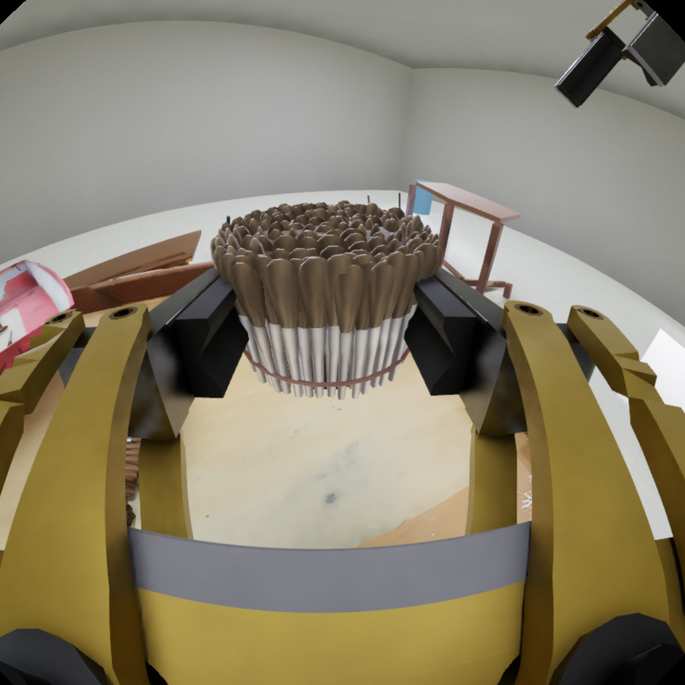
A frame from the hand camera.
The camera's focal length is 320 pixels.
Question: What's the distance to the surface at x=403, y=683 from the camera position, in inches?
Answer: 0.4in

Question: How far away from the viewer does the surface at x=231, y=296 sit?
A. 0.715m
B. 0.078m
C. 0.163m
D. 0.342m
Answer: B

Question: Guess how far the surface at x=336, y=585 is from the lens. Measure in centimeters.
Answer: 1.7cm

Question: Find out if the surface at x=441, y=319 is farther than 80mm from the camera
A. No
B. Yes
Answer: A

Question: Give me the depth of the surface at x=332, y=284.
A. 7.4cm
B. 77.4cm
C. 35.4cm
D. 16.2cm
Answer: A

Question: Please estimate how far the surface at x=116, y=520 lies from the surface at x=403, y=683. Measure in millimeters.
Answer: 23mm

